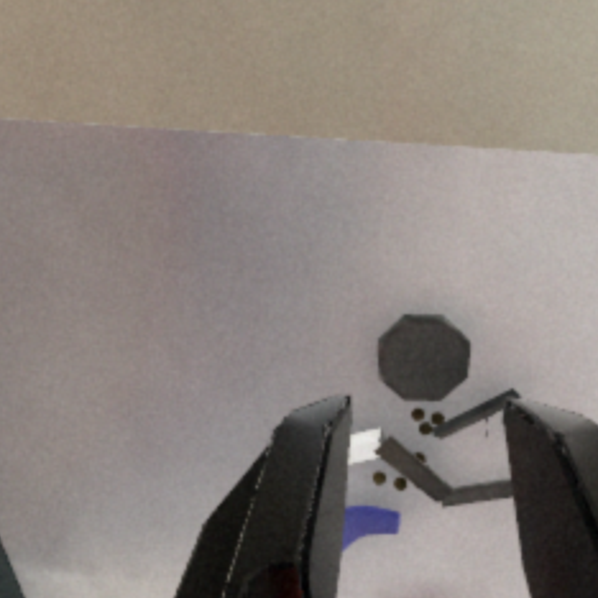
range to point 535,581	7 centimeters
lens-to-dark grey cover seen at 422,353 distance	12 centimeters
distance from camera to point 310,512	6 centimeters
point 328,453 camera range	7 centimeters
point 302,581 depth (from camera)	5 centimeters
